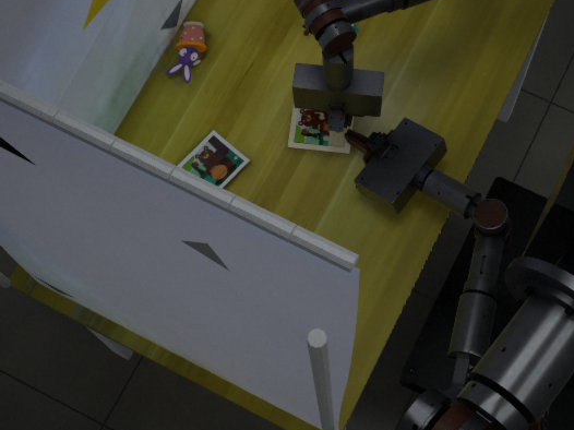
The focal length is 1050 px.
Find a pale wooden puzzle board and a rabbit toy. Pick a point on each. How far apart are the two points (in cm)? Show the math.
Pale wooden puzzle board: at (336, 141), depth ≈ 181.8 cm
Rabbit toy: at (195, 38), depth ≈ 185.6 cm
Gap across the image ≈ 31.0 cm
Depth gap = 185.6 - 181.8 = 3.8 cm
Straight-line distance = sqrt(gap across the image^2 + depth gap^2) = sqrt(31.0^2 + 3.8^2) = 31.2 cm
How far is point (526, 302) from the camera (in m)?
1.23
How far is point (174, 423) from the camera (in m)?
2.38
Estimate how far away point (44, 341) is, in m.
2.44
